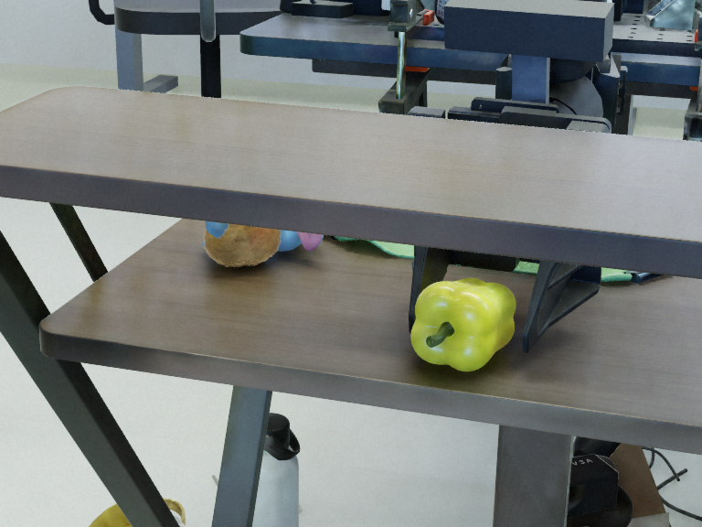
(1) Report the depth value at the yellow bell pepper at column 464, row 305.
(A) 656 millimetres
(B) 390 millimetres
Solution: (A) 656 millimetres
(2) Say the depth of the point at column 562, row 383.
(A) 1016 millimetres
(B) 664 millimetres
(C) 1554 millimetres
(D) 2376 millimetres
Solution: (B) 664 millimetres
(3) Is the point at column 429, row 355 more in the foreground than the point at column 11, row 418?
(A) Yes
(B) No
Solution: (A) Yes
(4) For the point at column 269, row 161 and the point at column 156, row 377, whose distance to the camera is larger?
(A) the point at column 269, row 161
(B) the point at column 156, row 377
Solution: (B) the point at column 156, row 377
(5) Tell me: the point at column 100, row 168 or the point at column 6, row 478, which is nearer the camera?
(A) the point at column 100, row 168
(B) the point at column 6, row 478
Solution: (A) the point at column 100, row 168
